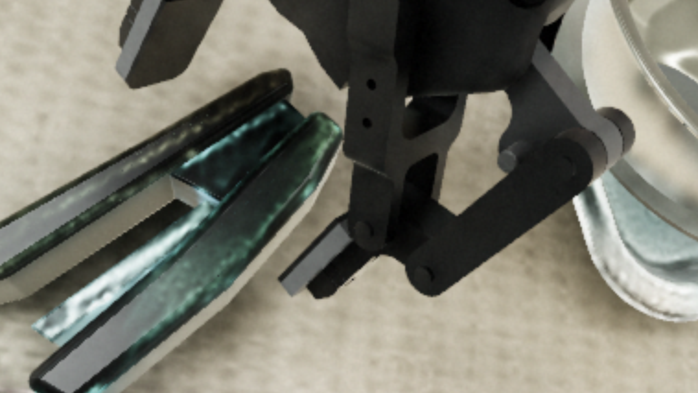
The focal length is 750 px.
| sensor-to-pixel x=686, y=119 distance | 21.2 cm |
| distance from the dark stapler at x=153, y=305 to pixel x=199, y=104 | 8.6 cm |
| depth order the dark stapler at x=153, y=305 vs pixel x=466, y=85 - farther | the dark stapler at x=153, y=305 |
| pixel x=41, y=190 distance to camera | 25.6 cm |
| pixel x=277, y=262 depth value | 26.0 cm |
| distance camera to pixel x=234, y=333 | 25.0 cm |
| farther of pixel x=46, y=238 and pixel x=199, y=104 | pixel x=199, y=104 |
